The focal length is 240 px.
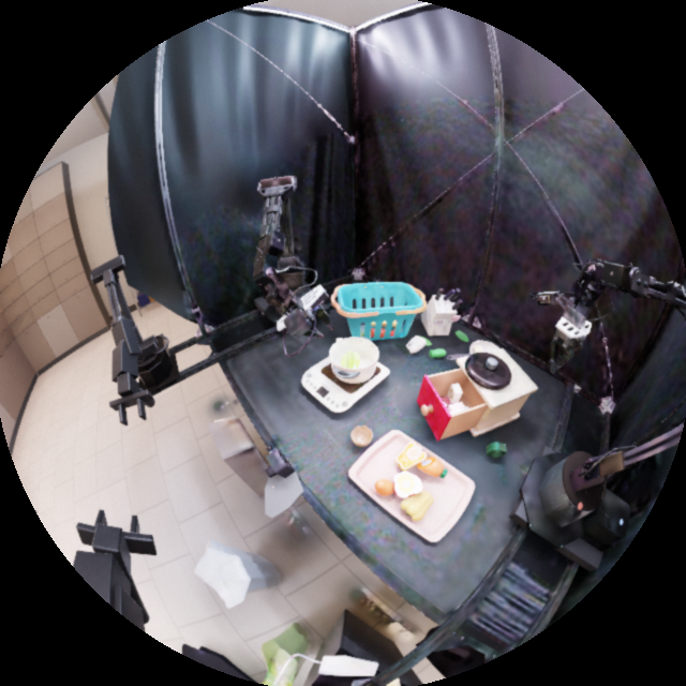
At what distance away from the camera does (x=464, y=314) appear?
0.807 meters

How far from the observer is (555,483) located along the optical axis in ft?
0.815

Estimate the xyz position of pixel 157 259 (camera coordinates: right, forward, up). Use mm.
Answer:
(-597, 583, 267)

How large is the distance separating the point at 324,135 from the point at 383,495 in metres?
1.116

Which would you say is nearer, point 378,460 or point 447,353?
point 378,460

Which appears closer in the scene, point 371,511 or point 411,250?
point 371,511

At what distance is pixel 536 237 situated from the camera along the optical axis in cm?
48.4

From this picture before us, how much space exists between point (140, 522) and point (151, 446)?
54.0cm

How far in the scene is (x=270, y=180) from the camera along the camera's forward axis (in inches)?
21.28

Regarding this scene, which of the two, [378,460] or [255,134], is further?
[255,134]

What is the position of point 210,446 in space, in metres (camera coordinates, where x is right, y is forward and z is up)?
(-0.796, 1.212, -0.622)

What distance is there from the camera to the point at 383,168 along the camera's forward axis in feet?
2.529

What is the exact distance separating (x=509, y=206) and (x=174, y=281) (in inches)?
41.76

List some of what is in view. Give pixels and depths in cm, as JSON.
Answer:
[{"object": "white kitchen appliance", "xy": [317, 381], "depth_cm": 57.4}, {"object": "orange yellow toy food", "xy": [414, 459], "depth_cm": 40.7}, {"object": "cream box", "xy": [481, 402], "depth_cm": 46.5}, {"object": "teal basket", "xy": [411, 296], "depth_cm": 73.7}, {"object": "black toy pot lid", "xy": [492, 369], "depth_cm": 44.0}]

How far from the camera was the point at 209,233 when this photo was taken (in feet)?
2.097

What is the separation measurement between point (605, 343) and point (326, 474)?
0.831 m

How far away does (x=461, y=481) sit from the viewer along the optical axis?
1.222 feet

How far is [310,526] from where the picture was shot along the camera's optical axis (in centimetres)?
88.6
